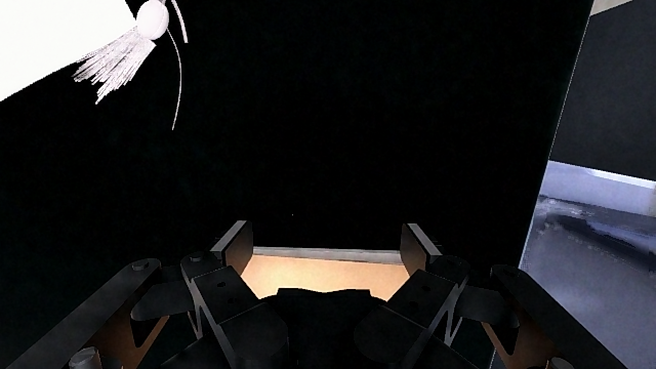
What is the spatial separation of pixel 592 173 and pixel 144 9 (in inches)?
29.83

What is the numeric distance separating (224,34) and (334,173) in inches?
3.83

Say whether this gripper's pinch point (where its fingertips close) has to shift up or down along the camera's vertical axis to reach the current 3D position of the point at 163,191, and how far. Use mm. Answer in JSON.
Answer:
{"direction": "up", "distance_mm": 25}

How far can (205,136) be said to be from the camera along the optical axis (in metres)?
0.15

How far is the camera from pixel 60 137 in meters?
0.15

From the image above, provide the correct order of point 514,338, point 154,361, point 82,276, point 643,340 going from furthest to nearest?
point 643,340 > point 154,361 > point 82,276 > point 514,338

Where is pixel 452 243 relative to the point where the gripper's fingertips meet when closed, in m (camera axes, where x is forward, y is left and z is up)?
(0.020, -0.085, -0.011)

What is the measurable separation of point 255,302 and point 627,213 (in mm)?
408

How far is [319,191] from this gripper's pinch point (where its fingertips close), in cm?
2.7

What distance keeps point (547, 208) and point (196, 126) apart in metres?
0.40

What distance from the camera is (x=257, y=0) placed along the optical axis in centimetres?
13.2

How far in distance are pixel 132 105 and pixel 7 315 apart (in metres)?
0.18

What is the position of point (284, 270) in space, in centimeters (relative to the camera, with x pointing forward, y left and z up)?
(16.4, 2.8, -5.5)

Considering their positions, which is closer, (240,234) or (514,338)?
(514,338)

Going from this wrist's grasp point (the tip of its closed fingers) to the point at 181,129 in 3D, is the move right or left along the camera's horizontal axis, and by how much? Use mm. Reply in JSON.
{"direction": "left", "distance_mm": 85}

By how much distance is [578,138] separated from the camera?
9.66 inches

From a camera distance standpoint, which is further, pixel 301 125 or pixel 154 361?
pixel 154 361

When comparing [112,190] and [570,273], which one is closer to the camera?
[112,190]

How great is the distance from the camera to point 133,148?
151 millimetres

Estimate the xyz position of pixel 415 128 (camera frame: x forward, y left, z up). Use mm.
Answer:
(151, -52, 33)

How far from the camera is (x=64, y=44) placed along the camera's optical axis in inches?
5.30

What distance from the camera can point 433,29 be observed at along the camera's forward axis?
0.14 m

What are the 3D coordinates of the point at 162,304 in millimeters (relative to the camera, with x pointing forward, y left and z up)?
(95, 62, -45)

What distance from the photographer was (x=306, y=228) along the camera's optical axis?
167 mm

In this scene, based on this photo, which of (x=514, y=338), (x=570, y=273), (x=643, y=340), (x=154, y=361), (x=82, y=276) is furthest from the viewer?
(x=570, y=273)

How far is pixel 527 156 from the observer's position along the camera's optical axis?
15.6cm

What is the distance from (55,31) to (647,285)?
18.05 inches
